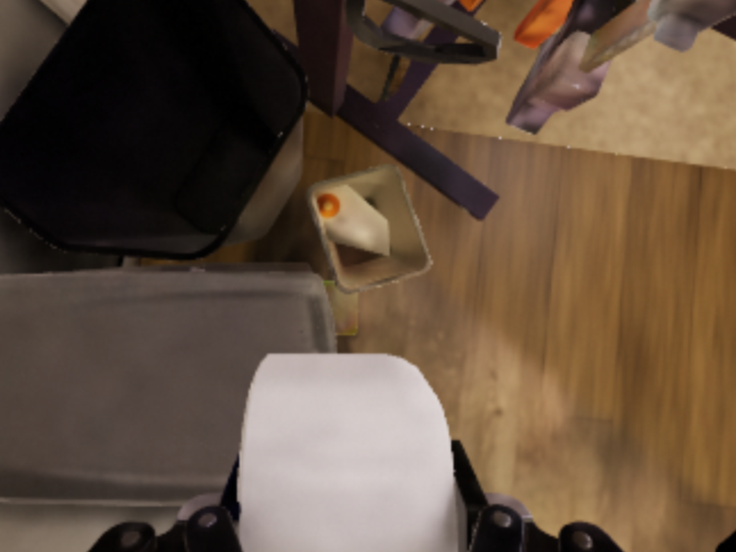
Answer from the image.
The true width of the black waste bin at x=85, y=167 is 43.7 centimetres.
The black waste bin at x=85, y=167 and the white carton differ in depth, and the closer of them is the black waste bin.
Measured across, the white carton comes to 11.0 centimetres.
